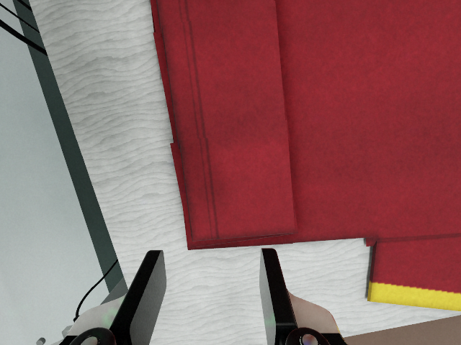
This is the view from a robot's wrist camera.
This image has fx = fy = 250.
### Find the distance between the surface at (205, 168) and the camera.
0.168 meters

### Find the distance between the surface at (372, 185) and the camera.
0.173 meters

### Find the distance between the surface at (163, 67) and the camera.
0.166 meters

### Which side would I find the surface at (372, 185) on relative to my fingers, left or right?
Right

### How far do I shift left or right to line up with the surface at (163, 67)?
Left: 0.037 meters

